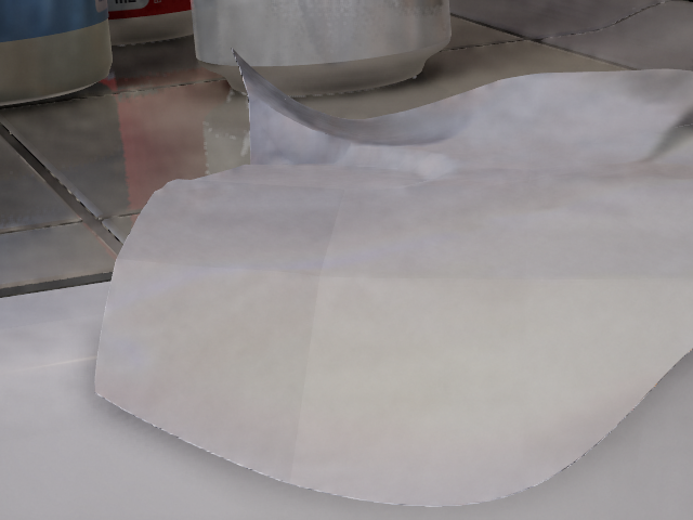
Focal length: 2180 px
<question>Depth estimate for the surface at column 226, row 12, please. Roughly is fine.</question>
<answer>54 cm</answer>
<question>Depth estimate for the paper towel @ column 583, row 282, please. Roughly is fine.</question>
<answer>35 cm</answer>
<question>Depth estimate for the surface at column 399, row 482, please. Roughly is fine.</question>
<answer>31 cm</answer>
